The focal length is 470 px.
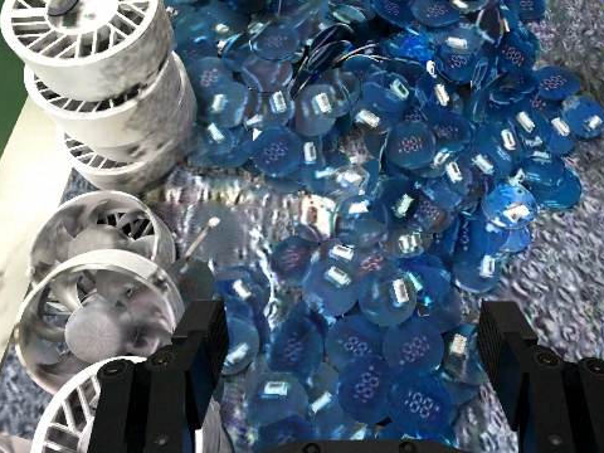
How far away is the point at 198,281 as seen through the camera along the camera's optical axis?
266 millimetres

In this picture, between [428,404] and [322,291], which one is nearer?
[428,404]

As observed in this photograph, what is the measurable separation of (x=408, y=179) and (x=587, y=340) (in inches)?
5.34

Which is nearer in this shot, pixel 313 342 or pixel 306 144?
pixel 313 342

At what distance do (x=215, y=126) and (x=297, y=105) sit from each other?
5.6 cm

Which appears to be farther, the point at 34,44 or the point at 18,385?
the point at 18,385

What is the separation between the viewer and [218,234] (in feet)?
0.99

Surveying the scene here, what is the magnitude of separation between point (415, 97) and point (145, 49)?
157mm

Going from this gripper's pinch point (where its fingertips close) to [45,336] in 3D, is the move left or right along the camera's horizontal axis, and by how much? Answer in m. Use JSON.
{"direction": "left", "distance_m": 0.142}

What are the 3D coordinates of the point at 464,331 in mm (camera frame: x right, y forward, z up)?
(91, 258, -59)

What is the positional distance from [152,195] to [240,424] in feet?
0.51

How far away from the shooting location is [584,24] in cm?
33.8

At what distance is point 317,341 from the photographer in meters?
0.26

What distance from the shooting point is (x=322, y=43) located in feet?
1.00

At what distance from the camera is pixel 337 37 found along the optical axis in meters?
0.31

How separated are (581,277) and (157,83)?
10.31 inches

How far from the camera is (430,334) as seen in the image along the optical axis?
0.828 ft

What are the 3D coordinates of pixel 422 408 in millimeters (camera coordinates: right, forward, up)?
(60, 233, -91)

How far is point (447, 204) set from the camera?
10.94 inches

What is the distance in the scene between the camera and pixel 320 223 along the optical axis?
28.8 centimetres

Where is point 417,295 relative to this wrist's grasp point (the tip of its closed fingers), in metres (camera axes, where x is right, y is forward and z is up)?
(0.050, 0.124, -0.013)

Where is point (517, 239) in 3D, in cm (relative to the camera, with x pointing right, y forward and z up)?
(13.1, 27.6, -0.8)

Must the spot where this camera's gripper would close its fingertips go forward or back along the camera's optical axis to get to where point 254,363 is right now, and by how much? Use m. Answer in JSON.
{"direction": "forward", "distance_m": 0.129}

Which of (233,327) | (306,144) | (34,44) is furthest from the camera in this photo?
(306,144)

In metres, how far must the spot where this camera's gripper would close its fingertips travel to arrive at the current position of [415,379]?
0.12

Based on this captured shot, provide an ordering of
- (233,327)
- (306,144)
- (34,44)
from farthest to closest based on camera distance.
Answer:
1. (306,144)
2. (233,327)
3. (34,44)

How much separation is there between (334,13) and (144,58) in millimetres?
134
